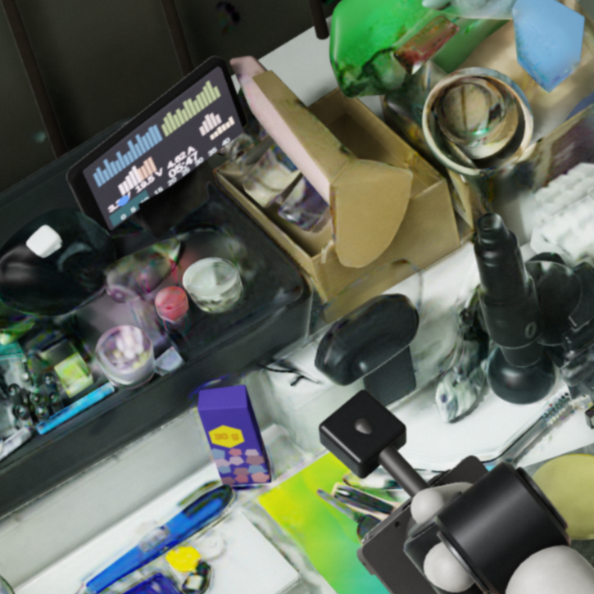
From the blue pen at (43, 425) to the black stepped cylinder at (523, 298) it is 1 ft.
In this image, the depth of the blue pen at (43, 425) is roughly 7 ft.
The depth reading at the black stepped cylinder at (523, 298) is 7 ft.
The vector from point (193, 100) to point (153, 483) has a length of 1 ft.
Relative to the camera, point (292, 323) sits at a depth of 7 ft.
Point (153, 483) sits 7 ft from the camera.
